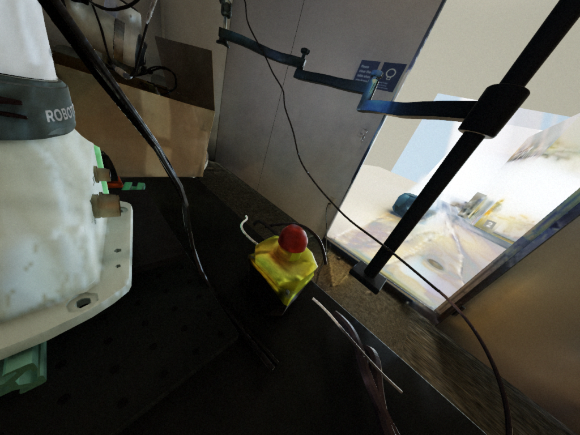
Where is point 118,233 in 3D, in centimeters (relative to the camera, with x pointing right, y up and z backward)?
(-19.0, -1.8, -19.8)

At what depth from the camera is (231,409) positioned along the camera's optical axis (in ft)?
0.49

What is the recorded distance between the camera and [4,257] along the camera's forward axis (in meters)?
0.10

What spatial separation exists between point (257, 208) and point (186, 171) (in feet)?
4.93

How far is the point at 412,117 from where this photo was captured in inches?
12.40

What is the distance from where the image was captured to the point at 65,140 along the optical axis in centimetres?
15.2

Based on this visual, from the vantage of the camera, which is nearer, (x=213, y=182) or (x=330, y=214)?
(x=330, y=214)

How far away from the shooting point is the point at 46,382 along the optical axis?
12.4 centimetres

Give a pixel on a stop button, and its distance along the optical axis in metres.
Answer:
[276,270], 0.205 metres

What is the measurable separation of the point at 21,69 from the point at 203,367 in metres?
0.27

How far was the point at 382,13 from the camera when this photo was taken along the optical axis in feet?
4.39

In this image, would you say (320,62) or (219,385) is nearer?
(219,385)

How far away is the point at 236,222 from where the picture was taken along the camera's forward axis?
377 millimetres

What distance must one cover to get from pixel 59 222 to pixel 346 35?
217.8cm

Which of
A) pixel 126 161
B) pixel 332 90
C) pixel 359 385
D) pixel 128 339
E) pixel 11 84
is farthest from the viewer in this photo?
pixel 332 90

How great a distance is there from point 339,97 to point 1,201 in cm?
198.2

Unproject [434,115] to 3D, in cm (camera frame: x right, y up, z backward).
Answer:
(21.9, 15.5, -27.1)

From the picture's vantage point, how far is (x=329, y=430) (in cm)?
15.8
